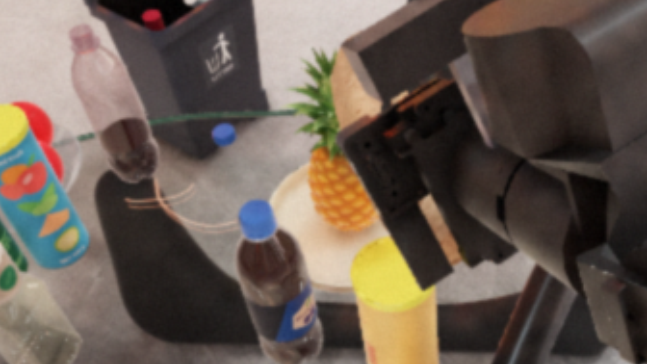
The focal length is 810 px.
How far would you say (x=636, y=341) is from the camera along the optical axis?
265mm

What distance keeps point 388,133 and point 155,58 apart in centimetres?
111.8

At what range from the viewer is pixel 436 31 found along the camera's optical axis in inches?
13.23

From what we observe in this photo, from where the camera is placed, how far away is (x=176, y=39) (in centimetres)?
140.8

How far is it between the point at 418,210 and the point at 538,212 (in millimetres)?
111

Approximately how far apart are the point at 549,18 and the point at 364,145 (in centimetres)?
14.6

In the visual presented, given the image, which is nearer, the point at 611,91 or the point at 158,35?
the point at 611,91

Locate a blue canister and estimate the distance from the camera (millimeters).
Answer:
(20, 168), 857 millimeters

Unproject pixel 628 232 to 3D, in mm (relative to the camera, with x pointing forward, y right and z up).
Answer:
(276, 106, -17)

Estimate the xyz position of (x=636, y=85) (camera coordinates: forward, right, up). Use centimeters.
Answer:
(26.3, 10.3, 3.2)

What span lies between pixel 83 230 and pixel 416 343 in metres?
0.470

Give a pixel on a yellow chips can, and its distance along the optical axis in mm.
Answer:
(389,355), 703 mm

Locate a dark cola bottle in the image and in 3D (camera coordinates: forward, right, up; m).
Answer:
(278, 291), at (0.728, -0.040, -0.098)

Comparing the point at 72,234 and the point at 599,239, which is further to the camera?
the point at 72,234

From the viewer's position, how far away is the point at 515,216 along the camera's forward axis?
33.2 centimetres

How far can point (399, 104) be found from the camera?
396 mm

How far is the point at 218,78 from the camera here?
1532 millimetres

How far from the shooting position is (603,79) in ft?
0.843

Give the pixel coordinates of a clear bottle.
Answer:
(114,118)

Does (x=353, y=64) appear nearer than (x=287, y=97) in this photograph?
Yes

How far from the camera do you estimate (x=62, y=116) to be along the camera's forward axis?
5.794 ft
